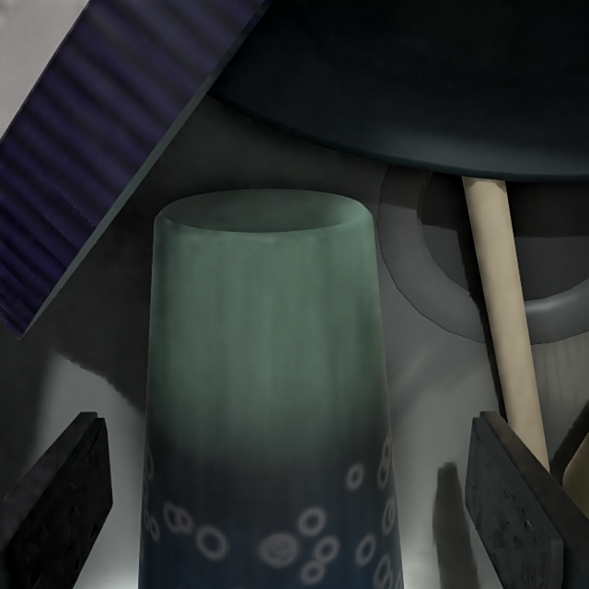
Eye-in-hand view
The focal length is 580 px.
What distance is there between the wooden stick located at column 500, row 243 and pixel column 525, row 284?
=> 3.0 cm
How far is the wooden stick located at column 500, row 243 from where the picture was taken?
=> 15.9 cm
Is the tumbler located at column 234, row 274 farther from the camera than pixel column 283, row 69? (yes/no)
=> No
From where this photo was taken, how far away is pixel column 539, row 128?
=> 14.8 cm
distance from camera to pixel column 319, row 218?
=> 13.4 cm
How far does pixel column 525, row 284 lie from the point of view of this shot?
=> 18.2 cm
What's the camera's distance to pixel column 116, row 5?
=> 9.6 cm
